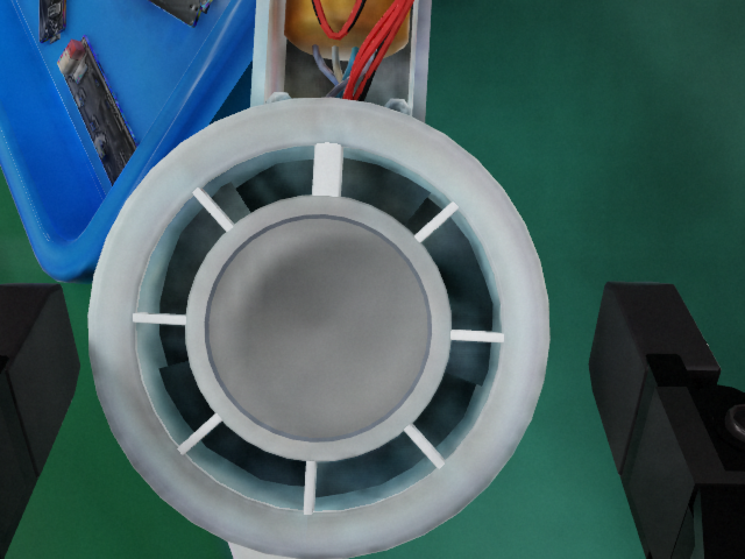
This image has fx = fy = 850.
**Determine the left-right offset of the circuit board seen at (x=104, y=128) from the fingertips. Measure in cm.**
Maybe 10.9 cm to the left.

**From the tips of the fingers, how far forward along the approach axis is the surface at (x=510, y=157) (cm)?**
13.6 cm forward.

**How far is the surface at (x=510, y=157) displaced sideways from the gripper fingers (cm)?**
That's 4.6 cm to the right.

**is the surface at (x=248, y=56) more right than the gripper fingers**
No

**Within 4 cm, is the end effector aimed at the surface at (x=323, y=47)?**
Yes

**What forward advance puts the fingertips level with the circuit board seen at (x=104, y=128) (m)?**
Around 0.244 m to go.

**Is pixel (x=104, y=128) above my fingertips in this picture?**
Yes.

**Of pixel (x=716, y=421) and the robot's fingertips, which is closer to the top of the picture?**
The robot's fingertips are nearer the top of the picture than pixel (x=716, y=421).

